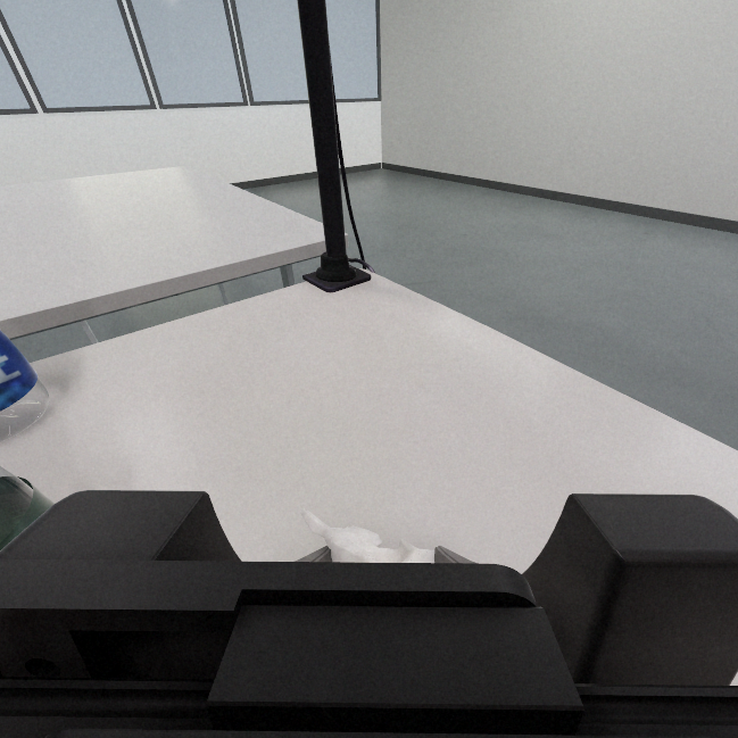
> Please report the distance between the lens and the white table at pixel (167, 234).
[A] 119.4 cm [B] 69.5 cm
[B]
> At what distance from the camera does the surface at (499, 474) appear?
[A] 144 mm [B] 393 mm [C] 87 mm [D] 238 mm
[D]
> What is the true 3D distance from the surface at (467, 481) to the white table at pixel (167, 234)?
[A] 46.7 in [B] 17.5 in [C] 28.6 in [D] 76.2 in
[C]
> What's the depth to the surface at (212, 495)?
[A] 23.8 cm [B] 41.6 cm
[A]
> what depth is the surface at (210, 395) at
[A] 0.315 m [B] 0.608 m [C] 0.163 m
[A]
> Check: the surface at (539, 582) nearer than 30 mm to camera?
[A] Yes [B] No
[B]
